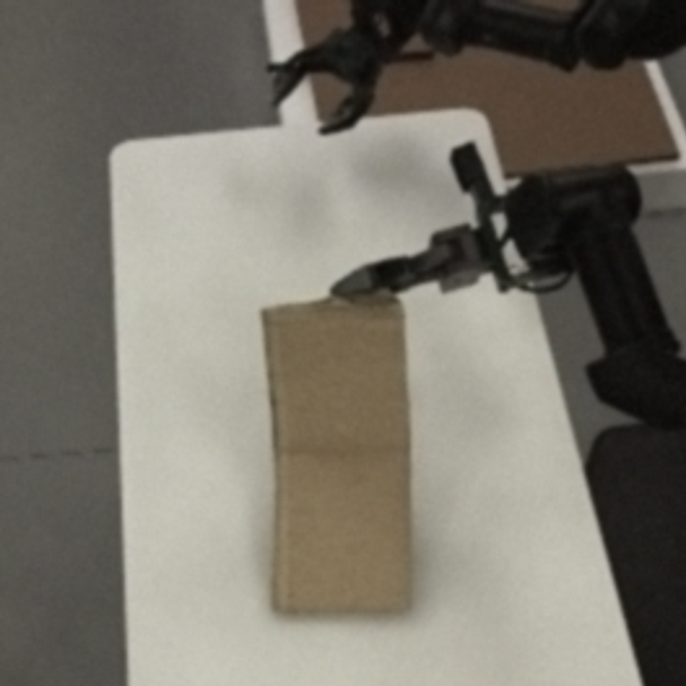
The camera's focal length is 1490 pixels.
Say the depth of the brown towel.
Answer: 5.9 feet.
How long is the brown towel, as best you can tell?
Answer: 1.2 feet.
How wide is the brown towel?
Answer: 0.6 feet.
What's the range from the camera to the box at (663, 183)?
Answer: 10.7 feet.
